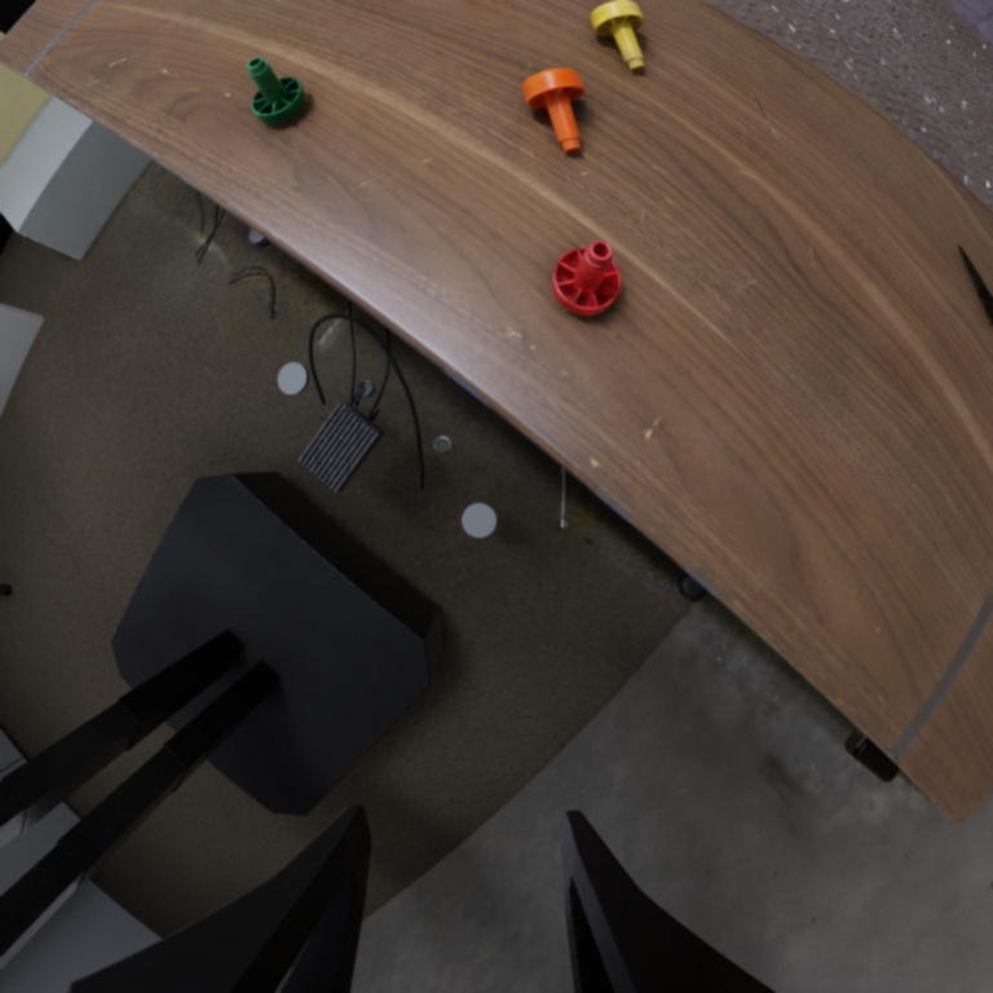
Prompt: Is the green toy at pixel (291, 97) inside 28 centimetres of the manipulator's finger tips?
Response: no

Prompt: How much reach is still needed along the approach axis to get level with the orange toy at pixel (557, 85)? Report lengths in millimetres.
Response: around 176 millimetres

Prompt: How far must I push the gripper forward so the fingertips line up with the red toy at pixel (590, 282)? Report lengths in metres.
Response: around 0.161 metres

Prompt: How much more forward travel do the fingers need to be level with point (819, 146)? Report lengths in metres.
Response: around 0.209 metres

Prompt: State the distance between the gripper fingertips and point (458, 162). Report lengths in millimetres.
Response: around 298 millimetres

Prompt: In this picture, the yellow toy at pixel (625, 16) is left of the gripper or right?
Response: right

